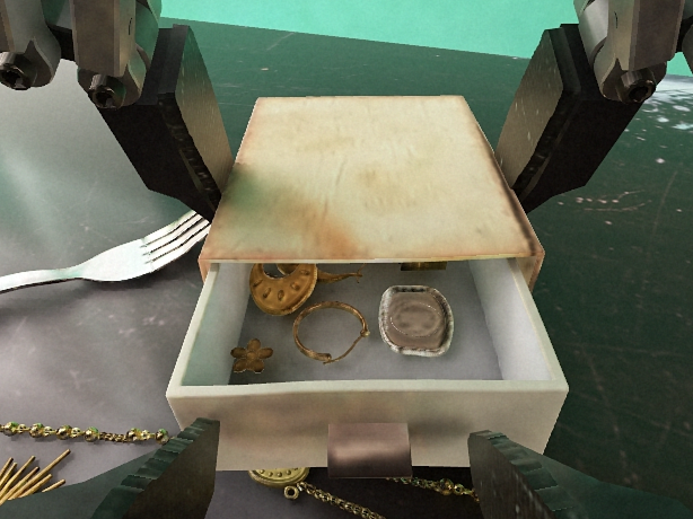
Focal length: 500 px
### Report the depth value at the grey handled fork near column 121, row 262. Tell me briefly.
Estimated at 6.9 in.

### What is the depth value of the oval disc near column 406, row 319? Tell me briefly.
Somewhere near 4.8 in.

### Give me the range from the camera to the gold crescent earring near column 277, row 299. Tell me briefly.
That's 4.8 in.

